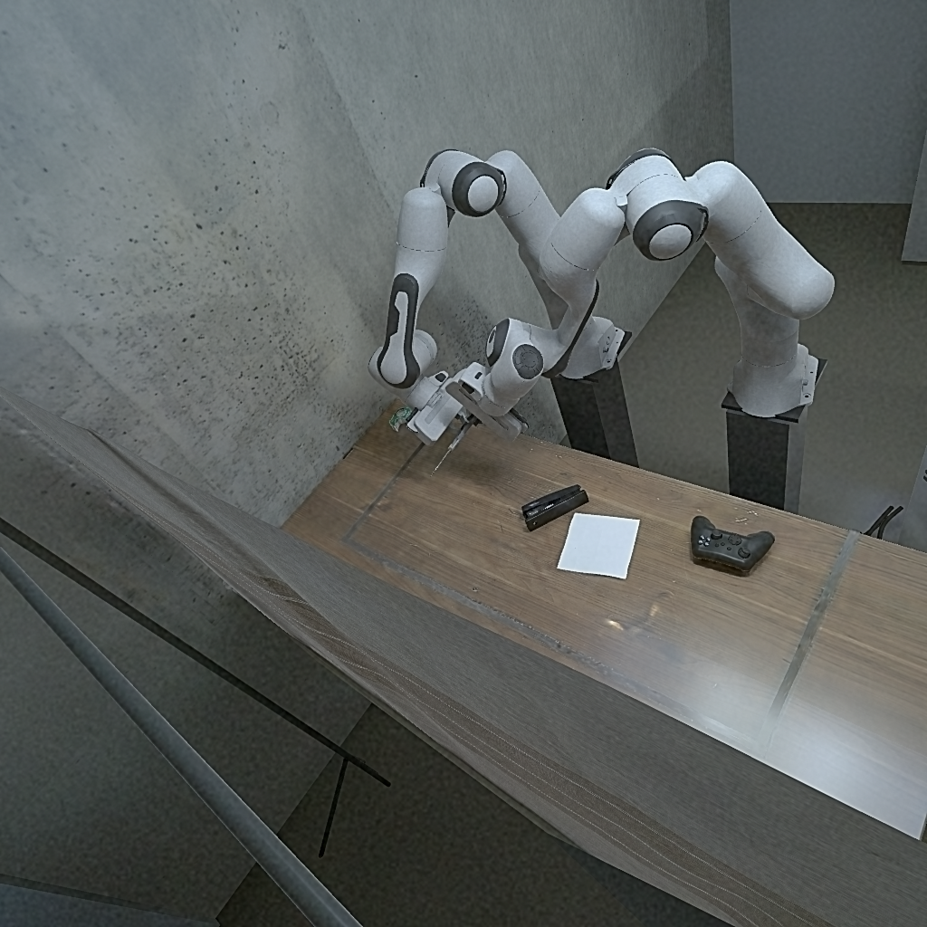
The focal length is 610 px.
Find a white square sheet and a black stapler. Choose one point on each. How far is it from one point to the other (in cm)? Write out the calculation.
White square sheet: pixel (596, 552), depth ~ 132.5 cm
Black stapler: pixel (544, 511), depth ~ 139.7 cm
Difference in the image plane ~ 13.1 cm
Depth difference = 139.7 - 132.5 = 7.2 cm
Straight-line distance = sqrt(difference in the image plane**2 + depth difference**2) = sqrt(13.1**2 + 7.2**2) = 14.9 cm
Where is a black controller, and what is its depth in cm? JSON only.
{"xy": [702, 533], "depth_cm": 122.3}
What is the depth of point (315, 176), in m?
1.514
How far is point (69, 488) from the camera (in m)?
1.282
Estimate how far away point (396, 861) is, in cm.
187.0
